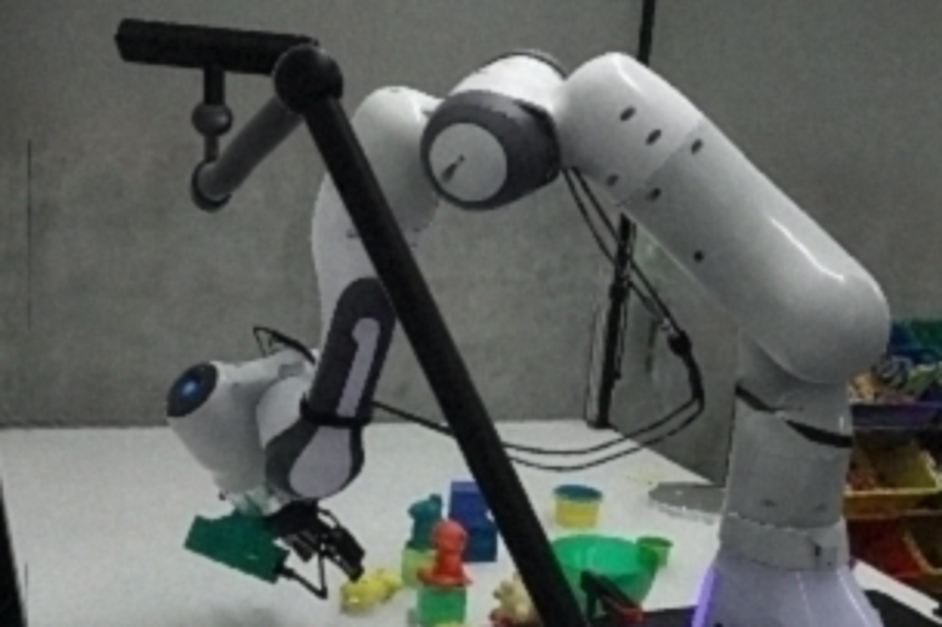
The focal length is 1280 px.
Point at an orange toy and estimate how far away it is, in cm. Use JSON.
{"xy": [446, 535], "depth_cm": 157.7}
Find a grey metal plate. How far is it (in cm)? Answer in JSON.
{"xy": [705, 498], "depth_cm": 221.7}
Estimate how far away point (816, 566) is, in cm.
116.3
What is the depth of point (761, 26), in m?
2.894
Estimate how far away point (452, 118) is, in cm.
106.9
